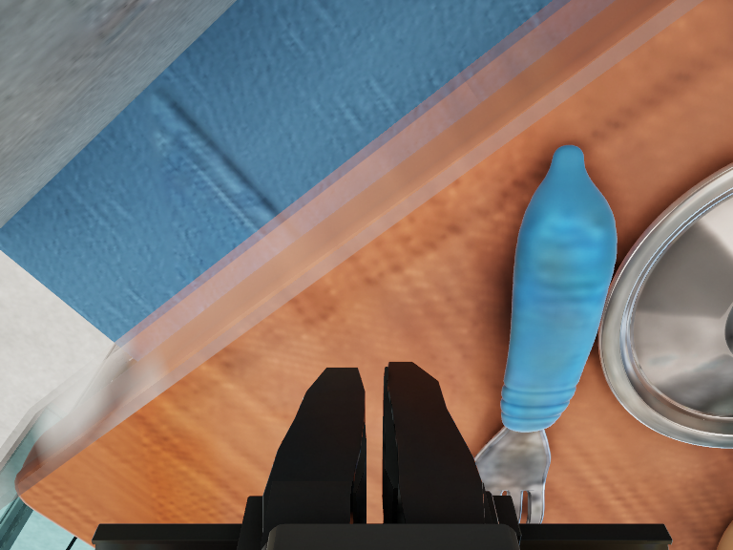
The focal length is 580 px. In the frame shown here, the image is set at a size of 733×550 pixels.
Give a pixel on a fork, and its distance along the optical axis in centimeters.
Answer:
[551, 364], 14.9 centimeters

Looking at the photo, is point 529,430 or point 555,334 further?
point 529,430

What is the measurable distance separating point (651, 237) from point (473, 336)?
0.053 m

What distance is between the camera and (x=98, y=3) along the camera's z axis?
15.8cm

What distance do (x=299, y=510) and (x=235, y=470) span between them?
0.354ft

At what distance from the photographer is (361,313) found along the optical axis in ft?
0.533

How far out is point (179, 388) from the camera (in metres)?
0.176

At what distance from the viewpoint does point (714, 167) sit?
141 millimetres

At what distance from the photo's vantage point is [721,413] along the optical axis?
0.582 ft

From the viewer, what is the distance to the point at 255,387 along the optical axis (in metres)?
0.176

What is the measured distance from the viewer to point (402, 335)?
0.544 ft

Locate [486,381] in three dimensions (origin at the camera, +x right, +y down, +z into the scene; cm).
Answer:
(3.6, 3.2, 17.4)

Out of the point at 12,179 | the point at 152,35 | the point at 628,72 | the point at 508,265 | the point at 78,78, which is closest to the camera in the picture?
the point at 628,72

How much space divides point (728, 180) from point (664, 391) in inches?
2.66

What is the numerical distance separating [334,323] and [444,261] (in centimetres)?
3.6

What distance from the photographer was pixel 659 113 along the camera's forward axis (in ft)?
0.442

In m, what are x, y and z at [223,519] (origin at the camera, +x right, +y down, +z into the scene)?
(-0.050, 0.086, 0.205)

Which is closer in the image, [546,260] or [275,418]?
[546,260]
